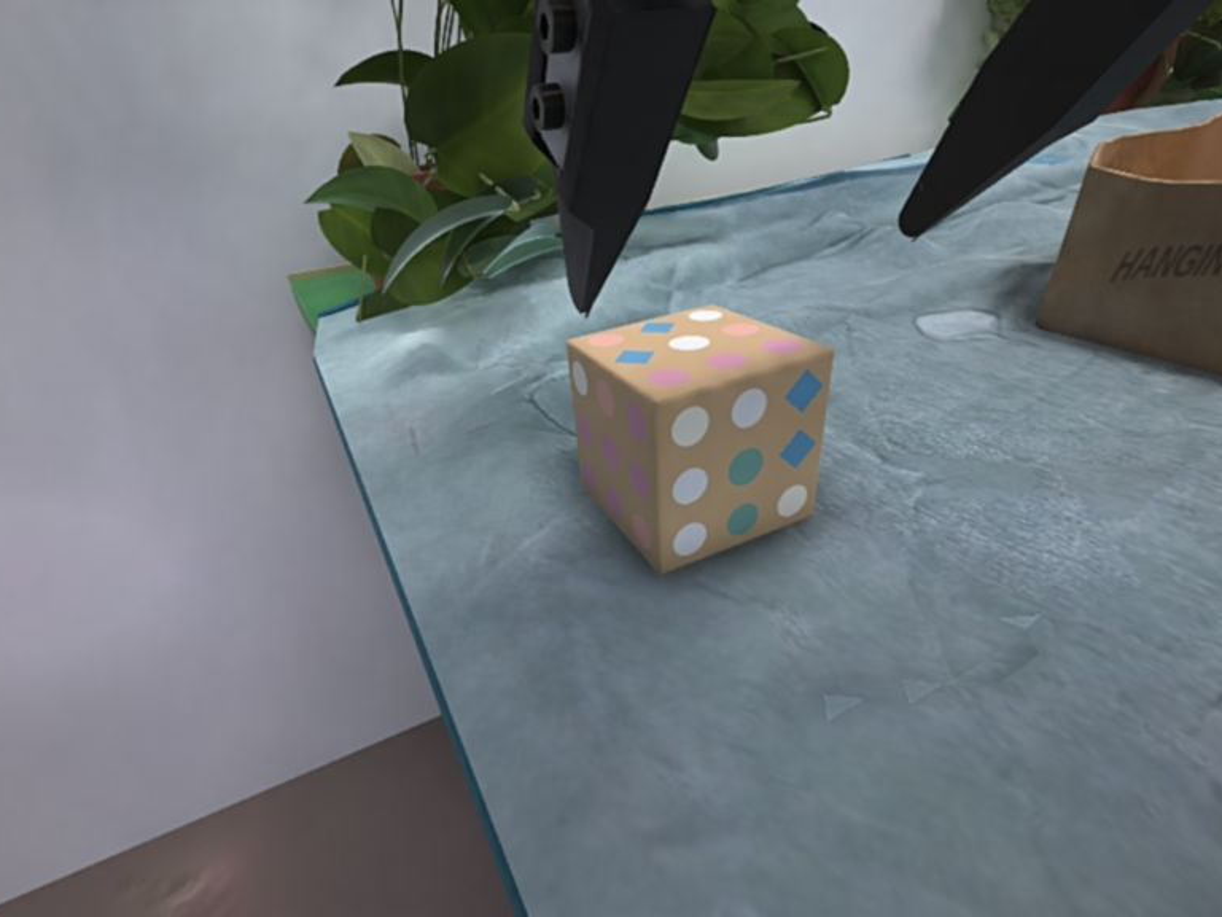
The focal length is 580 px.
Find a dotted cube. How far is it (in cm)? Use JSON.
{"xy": [699, 465], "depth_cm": 15.6}
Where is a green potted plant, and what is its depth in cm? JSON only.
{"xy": [446, 220], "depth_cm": 24.7}
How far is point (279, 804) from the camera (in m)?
0.90
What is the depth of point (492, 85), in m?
0.28
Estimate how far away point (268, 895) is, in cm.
79.4
